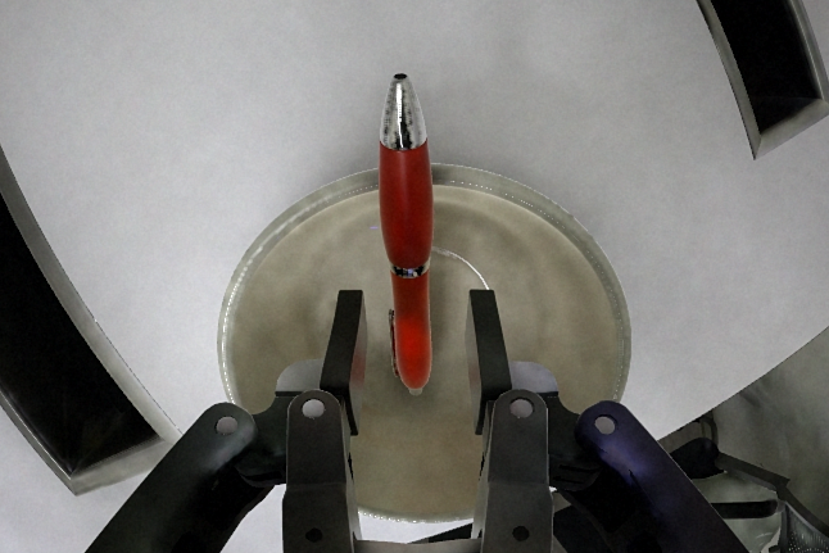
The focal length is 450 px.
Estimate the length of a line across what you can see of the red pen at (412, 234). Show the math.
Actual size ≈ 1.3 cm
Opposite edges: (382, 234), (433, 234)
Size in the image = 433 - 382 = 51 px
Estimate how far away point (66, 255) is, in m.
0.185
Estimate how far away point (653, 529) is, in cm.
7.0
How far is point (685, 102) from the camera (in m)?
0.158
